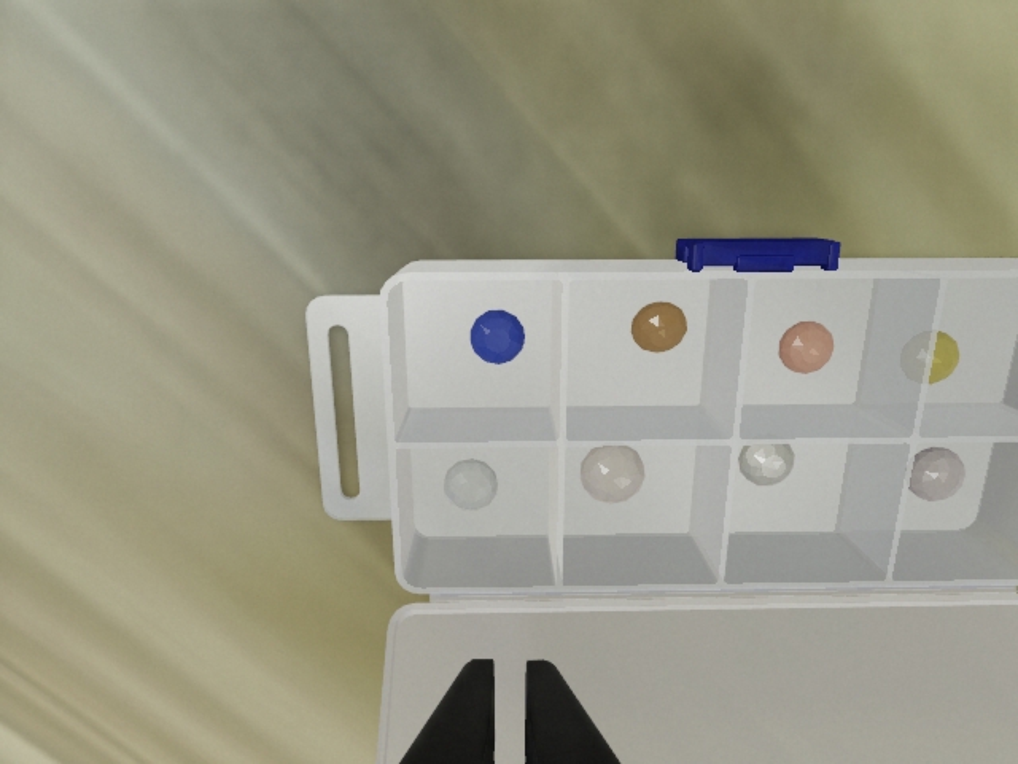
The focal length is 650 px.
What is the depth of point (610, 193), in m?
0.130
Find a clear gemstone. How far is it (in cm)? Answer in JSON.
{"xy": [462, 492], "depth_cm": 13.7}
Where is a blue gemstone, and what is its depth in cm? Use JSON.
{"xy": [500, 336], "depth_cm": 12.8}
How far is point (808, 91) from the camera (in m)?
0.125
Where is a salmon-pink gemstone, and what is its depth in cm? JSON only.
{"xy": [804, 354], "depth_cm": 13.1}
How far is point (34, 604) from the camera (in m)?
0.153
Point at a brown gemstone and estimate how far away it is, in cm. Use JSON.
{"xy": [656, 328], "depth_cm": 12.8}
